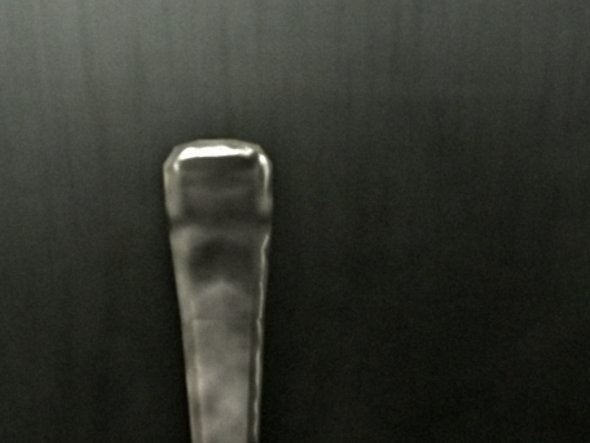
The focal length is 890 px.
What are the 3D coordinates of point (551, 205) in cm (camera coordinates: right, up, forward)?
(4.1, 0.3, 14.5)

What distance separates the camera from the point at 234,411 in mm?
148

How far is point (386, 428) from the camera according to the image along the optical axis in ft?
0.515

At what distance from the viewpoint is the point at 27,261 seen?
0.144 m

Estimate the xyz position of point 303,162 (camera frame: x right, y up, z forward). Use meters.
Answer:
(0.001, 0.009, 0.141)

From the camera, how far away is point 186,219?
0.141m

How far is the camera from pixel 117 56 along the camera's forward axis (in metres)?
0.134

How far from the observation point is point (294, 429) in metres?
0.156

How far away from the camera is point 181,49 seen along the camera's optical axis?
5.29 inches

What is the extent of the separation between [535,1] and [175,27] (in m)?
0.054

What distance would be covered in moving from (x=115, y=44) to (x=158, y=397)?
6.0 cm

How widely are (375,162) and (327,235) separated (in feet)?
0.046

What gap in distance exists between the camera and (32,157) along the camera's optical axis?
13.9cm

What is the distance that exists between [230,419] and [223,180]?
4.0cm
